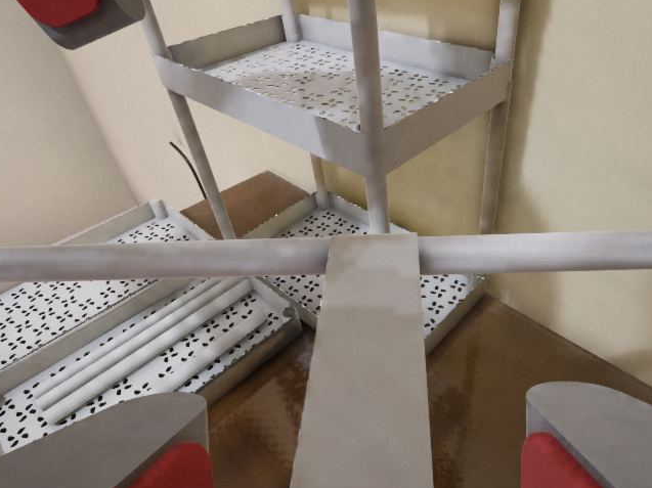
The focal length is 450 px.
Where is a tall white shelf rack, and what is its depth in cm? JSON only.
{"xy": [253, 41], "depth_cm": 54.8}
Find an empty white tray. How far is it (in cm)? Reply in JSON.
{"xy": [59, 308], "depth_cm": 60.7}
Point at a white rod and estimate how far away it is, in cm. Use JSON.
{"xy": [206, 357], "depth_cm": 51.4}
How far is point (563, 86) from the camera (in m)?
0.387
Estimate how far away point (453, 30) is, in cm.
43.6
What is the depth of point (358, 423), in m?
0.120
